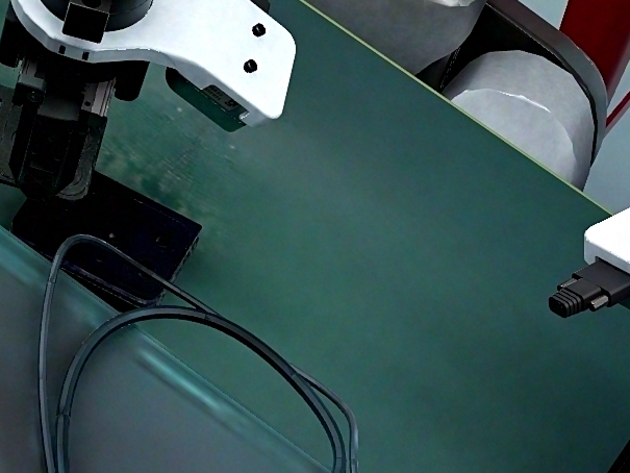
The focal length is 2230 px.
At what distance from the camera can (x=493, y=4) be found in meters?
1.232

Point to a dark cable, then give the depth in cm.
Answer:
(49, 287), 72.8 cm

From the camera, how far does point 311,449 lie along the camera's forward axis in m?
0.988

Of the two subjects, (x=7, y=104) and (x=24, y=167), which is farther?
(x=7, y=104)

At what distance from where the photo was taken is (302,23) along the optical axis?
3.712 ft

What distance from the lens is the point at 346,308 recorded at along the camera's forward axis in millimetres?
1036

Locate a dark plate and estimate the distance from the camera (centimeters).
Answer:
(68, 264), 99.7 centimeters

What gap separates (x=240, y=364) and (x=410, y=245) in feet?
0.375

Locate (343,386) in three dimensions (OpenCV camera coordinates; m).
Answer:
(0.013, 0.068, 1.011)

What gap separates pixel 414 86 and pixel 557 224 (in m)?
0.102

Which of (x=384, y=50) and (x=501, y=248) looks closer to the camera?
(x=501, y=248)

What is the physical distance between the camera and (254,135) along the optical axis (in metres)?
1.082

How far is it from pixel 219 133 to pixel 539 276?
0.170 metres

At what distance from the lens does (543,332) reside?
105.6cm

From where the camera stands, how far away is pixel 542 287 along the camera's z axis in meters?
1.071

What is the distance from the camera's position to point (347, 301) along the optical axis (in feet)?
3.409

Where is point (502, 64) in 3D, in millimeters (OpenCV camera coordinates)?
(103, -95, 1224)

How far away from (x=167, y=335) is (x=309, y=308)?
0.071 metres

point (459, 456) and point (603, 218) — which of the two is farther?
point (603, 218)
